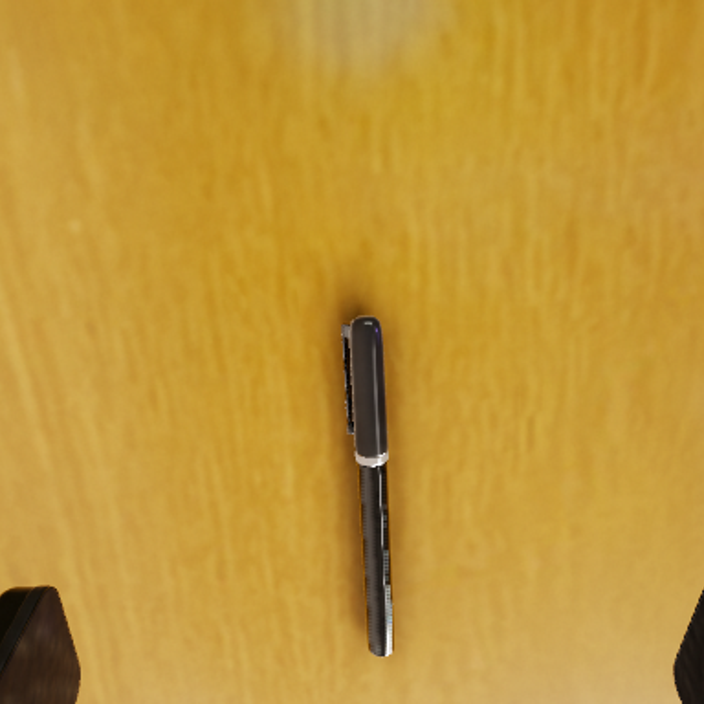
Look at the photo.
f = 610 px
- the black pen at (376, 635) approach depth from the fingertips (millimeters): 88
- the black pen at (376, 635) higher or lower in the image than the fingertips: lower
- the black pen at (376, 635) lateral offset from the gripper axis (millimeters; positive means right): 11
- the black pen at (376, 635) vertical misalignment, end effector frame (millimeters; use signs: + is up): -133
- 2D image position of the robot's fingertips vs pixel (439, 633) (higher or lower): higher
